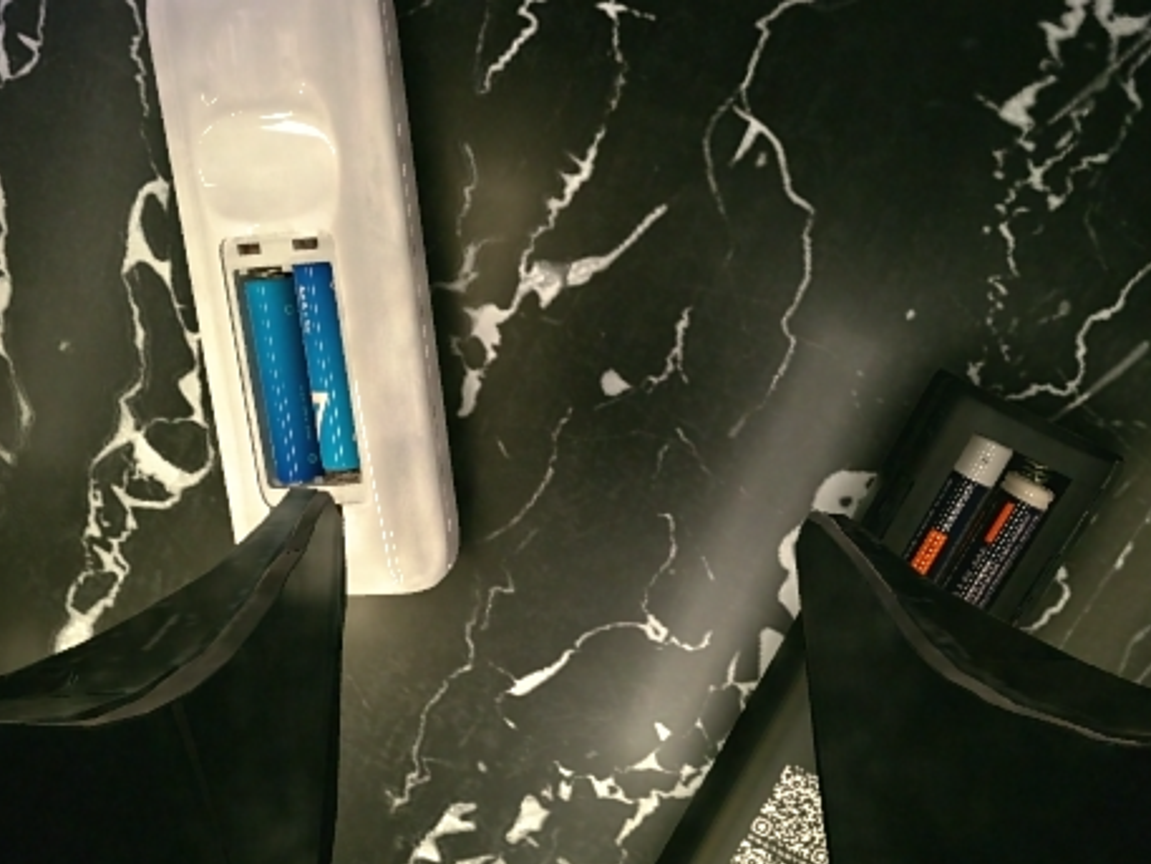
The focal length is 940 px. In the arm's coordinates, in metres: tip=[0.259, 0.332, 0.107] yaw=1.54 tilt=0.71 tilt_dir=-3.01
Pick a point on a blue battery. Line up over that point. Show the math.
Blue battery: at (275, 346)
Where the gripper would land: (631, 412)
Offset right in the image: about -0.072 m
Offset up in the image: about 0.016 m
Image right, in the arm's axes = (cos(yaw), sin(yaw)) = (cos(1.54), sin(1.54)) = (0.031, 1.000)
Image up, in the arm's axes = (-sin(yaw), cos(yaw)) = (-1.000, 0.031)
Move = offset right * image right + offset up * image up = -0.072 * (0.031, 1.000) + 0.016 * (-1.000, 0.031) = (-0.018, -0.072) m
Target = tip + move = (0.259, 0.332) + (-0.018, -0.072) = (0.241, 0.260) m
Distance to move = sqrt((-0.018)^2 + (-0.072)^2) = 0.074 m
Already lined up (within 0.02 m)? 0.074 >= 0.02, so no
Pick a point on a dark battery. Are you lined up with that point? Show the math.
Dark battery: at (928, 552)
Where the gripper would land: (631, 412)
Offset right in the image: about 0.063 m
Offset up in the image: about -0.024 m
Image right, in the arm's axes = (cos(yaw), sin(yaw)) = (cos(1.54), sin(1.54)) = (0.031, 1.000)
Image up, in the arm's axes = (-sin(yaw), cos(yaw)) = (-1.000, 0.031)
Move = offset right * image right + offset up * image up = 0.063 * (0.031, 1.000) + (-0.024) * (-1.000, 0.031) = (0.026, 0.062) m
Target = tip + move = (0.259, 0.332) + (0.026, 0.062) = (0.285, 0.394) m
Distance to move = sqrt(0.026^2 + 0.062^2) = 0.067 m
Lined up (within 0.02 m)? 0.067 >= 0.02, so no
